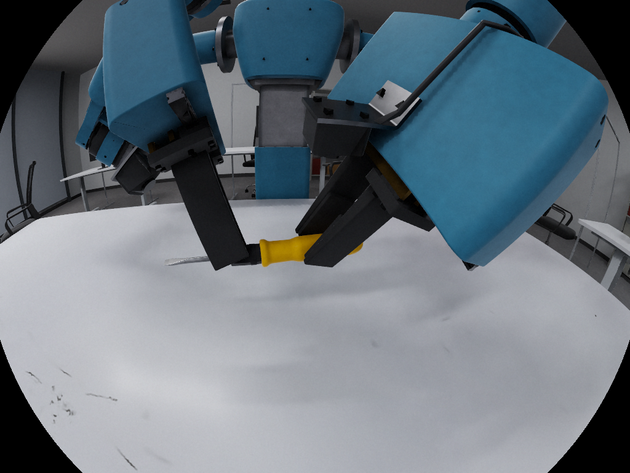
[request] Which of the point at (464, 405) and the point at (252, 202) is at the greater distance from the camera?
[reply] point at (252, 202)
[request] What's the distance to the yellow screwdriver handle @ (292, 249) from the camera position (millimeters)? Just the number.
[reply] 150
[request] If you stretched a string from the point at (382, 42) straight to the yellow screwdriver handle @ (292, 249), how long would it be (millimeters)? Just the number.
[reply] 146
[request] I'm wondering how far the point at (145, 429) is from the point at (345, 250). In millimeters, please. Just the number.
[reply] 184
[request] Could you estimate how far the point at (281, 165) is from the camera (millimeters)? Just the number.
[reply] 545
